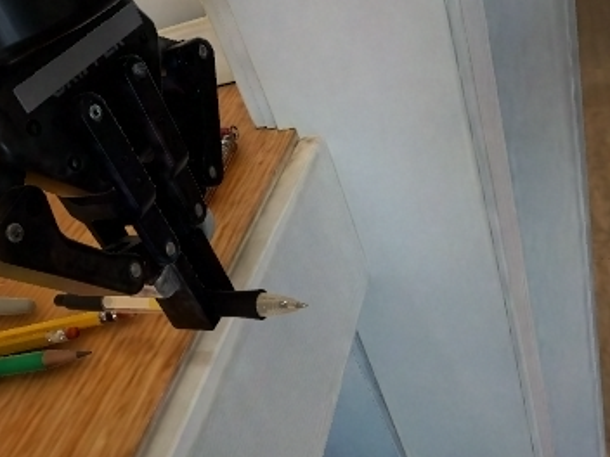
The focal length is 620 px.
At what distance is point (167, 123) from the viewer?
216 millimetres

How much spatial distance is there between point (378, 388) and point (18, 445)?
0.417 meters

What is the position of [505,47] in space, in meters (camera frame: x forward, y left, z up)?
(0.492, -0.154, 0.140)

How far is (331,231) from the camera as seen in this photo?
0.451 meters

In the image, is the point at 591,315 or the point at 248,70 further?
the point at 591,315

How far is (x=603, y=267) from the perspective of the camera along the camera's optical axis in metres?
1.241

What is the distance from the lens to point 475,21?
0.405 m

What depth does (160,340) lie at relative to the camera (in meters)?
0.310

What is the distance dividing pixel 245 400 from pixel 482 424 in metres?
0.379

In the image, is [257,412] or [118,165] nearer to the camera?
[118,165]

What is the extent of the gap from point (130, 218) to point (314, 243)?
0.223 metres

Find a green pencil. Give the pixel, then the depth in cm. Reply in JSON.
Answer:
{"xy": [0, 366], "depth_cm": 31.9}

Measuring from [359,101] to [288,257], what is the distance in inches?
4.82

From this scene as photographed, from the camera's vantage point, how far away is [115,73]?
201 millimetres

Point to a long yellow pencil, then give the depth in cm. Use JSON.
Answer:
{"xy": [40, 328], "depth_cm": 33.7}

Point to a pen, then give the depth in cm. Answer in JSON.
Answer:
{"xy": [234, 307], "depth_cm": 24.1}

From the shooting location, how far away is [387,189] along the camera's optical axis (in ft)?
1.528

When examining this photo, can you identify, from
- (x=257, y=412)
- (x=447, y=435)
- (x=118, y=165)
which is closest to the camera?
(x=118, y=165)

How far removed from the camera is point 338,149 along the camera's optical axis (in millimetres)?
454

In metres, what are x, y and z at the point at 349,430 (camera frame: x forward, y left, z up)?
(0.908, -0.064, -0.295)
